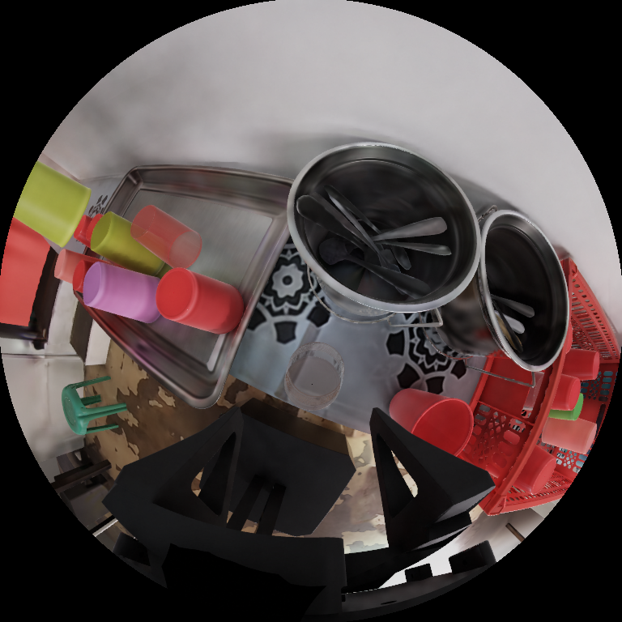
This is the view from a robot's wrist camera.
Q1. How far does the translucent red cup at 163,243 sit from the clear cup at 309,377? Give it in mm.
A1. ~249 millimeters

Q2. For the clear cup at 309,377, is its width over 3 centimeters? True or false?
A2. true

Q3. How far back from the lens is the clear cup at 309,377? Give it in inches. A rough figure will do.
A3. ~7 inches

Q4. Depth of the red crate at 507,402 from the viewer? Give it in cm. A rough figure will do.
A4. ~18 centimeters

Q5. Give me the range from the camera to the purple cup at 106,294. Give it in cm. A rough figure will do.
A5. ~18 centimeters

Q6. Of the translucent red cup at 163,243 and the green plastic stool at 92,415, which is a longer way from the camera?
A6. the green plastic stool

